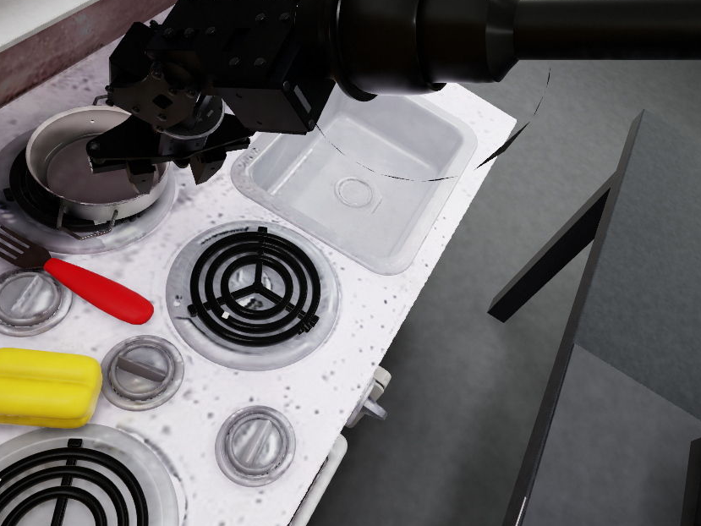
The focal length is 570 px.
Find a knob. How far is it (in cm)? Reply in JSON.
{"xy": [259, 446], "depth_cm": 38.9}
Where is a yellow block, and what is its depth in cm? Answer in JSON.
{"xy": [28, 392], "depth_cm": 33.9}
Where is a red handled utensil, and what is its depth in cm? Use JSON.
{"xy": [98, 290], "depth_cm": 40.9}
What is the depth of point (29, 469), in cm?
34.9
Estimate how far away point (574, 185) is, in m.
1.456
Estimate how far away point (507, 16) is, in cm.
18.9
